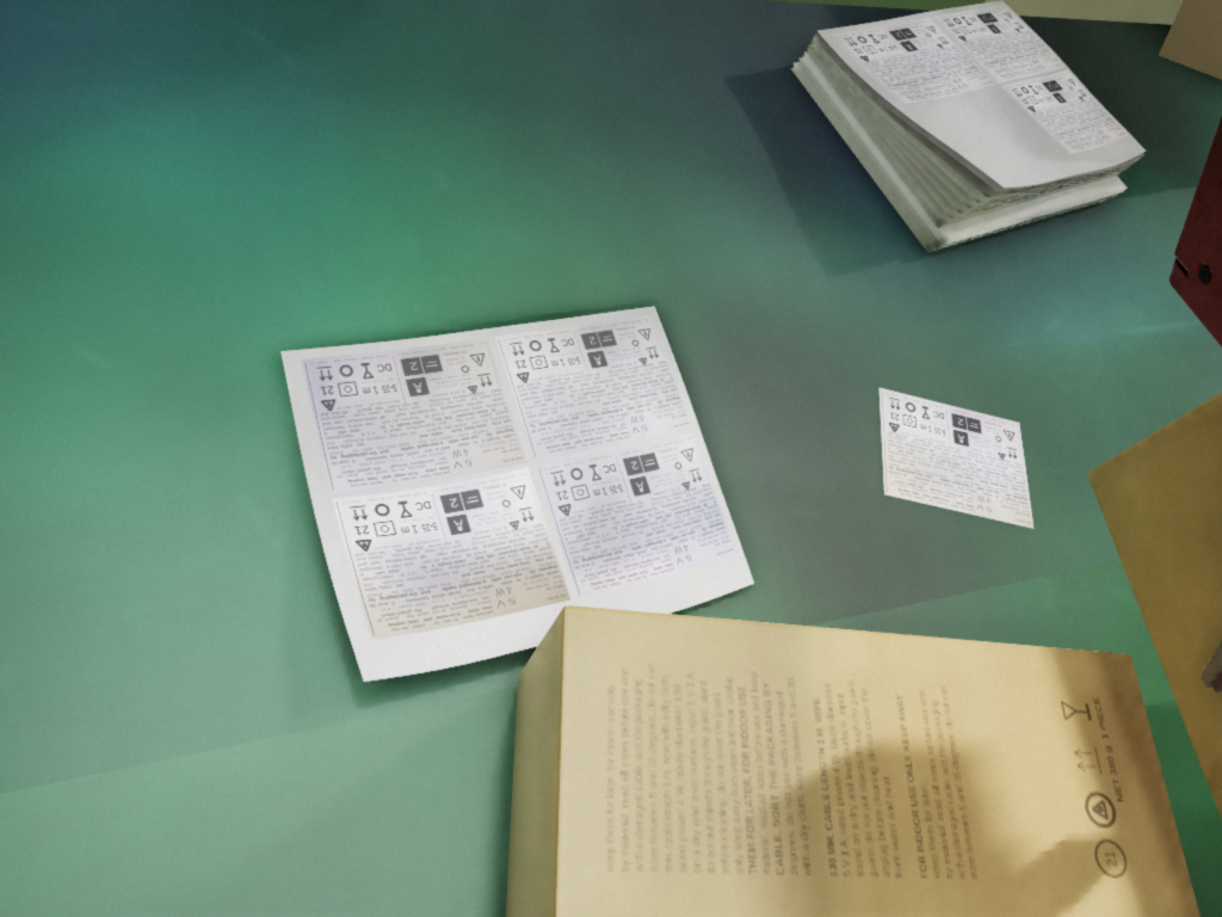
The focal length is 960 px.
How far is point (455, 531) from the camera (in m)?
0.385
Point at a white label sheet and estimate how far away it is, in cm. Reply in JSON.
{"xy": [498, 642], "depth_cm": 36.6}
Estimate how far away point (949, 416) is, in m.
0.496
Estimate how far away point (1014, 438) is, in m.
0.501
